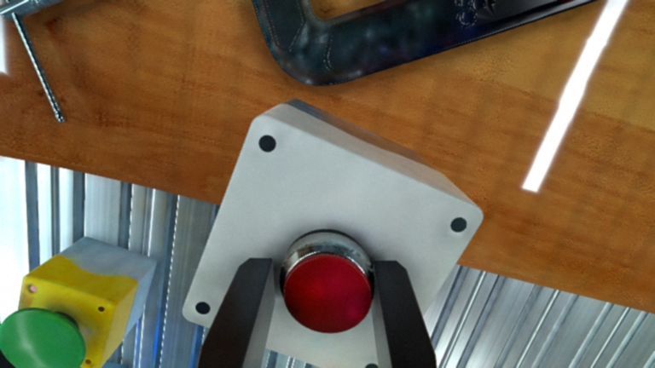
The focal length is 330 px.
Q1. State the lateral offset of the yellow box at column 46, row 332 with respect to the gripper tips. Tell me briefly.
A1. It comes to 195 millimeters left.

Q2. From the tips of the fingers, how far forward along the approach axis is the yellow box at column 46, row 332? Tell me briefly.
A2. 103 millimeters.

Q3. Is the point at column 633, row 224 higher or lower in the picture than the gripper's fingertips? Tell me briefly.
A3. The point at column 633, row 224 is higher in the picture.

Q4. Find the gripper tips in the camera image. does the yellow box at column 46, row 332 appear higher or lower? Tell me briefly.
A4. In the camera image, the yellow box at column 46, row 332 appears lower than the gripper tips.

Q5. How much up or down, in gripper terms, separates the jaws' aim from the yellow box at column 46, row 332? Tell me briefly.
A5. Just 109 millimeters down.

